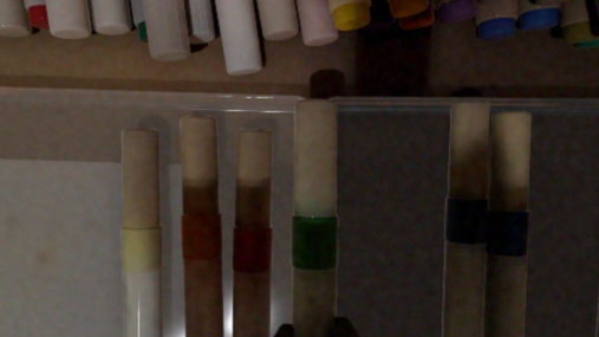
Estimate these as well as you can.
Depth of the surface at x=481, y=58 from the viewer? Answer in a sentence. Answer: It's 13.1 cm away.
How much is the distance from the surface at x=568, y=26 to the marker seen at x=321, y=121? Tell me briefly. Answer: Around 7.0 cm, point to point.
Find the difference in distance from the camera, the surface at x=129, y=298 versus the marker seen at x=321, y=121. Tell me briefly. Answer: About 2.0 cm further away.
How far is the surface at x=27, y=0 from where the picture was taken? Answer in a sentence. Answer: That's 12.2 cm.
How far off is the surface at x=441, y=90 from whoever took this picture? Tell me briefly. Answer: Roughly 13.1 cm from the viewpoint.
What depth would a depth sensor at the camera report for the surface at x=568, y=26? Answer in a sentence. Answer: I'd say 11.7 cm.
